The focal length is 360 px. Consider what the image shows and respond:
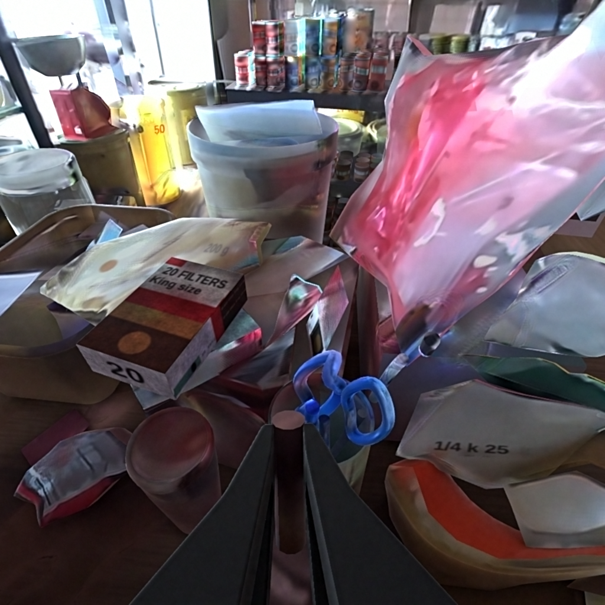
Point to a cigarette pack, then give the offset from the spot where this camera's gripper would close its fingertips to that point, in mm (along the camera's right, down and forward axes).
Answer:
[247,341], offset (-32, -15, 130)

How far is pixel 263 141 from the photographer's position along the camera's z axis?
1.341ft

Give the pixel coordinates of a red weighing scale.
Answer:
(61, 49)

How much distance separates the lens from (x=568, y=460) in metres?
0.26

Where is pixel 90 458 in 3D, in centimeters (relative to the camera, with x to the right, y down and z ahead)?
(-17.1, 12.6, 29.2)

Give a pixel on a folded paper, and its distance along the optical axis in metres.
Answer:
(254, 125), 0.404 metres

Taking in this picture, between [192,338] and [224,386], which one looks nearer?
[192,338]

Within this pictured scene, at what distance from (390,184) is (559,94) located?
0.482 feet

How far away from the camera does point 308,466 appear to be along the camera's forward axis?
82mm

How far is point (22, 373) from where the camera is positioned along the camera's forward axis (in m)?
0.33

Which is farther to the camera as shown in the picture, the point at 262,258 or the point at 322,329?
the point at 262,258

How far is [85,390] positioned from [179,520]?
170mm

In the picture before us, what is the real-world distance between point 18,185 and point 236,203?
31.3cm

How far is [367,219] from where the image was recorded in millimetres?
364

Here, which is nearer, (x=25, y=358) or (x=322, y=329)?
(x=322, y=329)

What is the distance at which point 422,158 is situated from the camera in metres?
0.33

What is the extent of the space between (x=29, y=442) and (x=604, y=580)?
0.48 m

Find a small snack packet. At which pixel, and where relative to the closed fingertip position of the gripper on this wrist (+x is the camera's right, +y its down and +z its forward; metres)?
[61, 487], offset (-0.185, 0.104, 0.174)

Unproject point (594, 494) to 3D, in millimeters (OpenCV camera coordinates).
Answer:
(192, 127, 238)

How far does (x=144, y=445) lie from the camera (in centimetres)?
23.0

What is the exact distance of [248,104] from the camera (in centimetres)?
40.2
